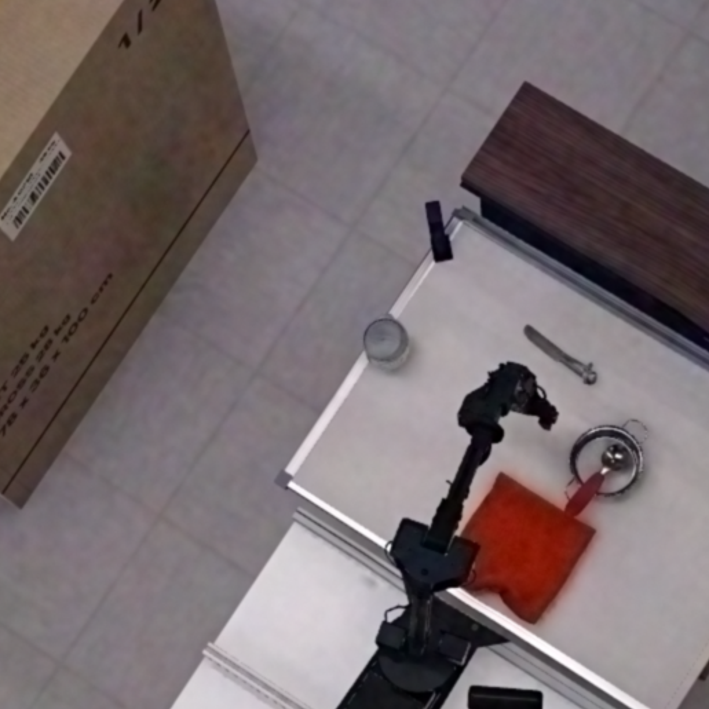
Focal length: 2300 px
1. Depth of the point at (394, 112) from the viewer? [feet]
13.5
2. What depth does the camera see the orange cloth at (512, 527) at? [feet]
10.4
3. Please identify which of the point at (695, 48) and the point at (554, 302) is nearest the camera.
point at (554, 302)
